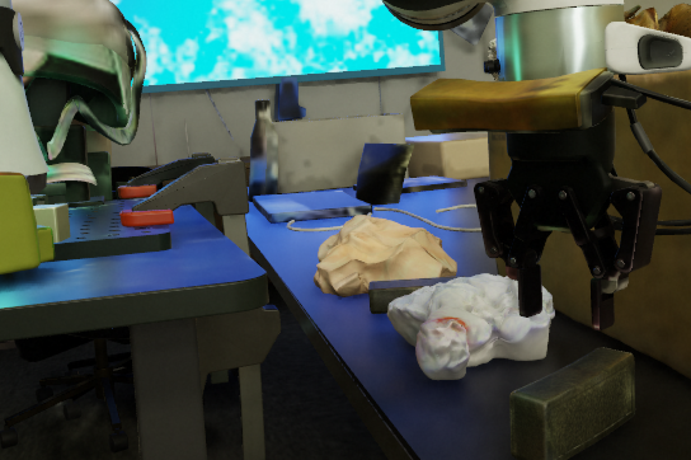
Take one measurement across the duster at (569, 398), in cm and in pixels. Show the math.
Real size ≈ 5.9 cm
Edge pixels: (555, 371), (593, 444)
Apparent size = √((593 − 555)² + (444 − 371)²) = 82 px
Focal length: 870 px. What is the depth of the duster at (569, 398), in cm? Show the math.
Distance = focal length × real size ÷ apparent size = 870 × 5.9 ÷ 82 = 62.6 cm
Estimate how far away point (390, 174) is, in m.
2.14
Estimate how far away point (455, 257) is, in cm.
137.2
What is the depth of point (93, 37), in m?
0.90
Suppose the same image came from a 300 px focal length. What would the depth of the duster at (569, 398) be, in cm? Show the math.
Distance = focal length × real size ÷ apparent size = 300 × 5.9 ÷ 82 = 21.6 cm
